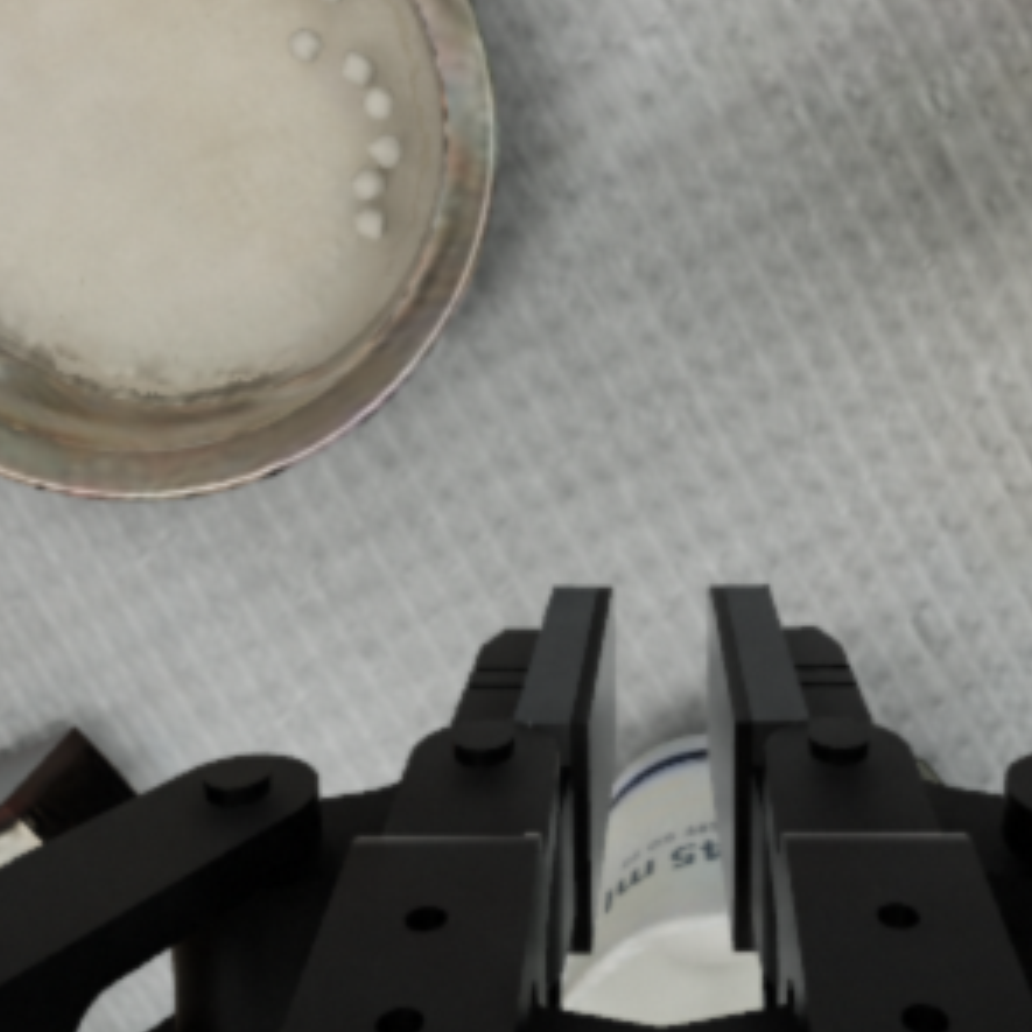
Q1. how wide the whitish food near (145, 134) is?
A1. 3.3 centimetres.

